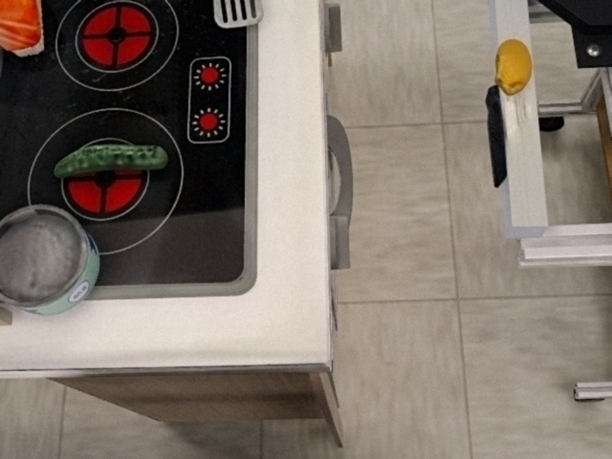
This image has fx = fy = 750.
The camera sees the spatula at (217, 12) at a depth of fifty-four centimetres.
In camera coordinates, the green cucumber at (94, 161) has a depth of fifty centimetres.
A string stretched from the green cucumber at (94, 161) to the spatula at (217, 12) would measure fourteen centimetres.
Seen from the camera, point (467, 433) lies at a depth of one hundred nine centimetres.
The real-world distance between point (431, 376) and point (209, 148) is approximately seventy-two centimetres.
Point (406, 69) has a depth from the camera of one hundred thirty centimetres.
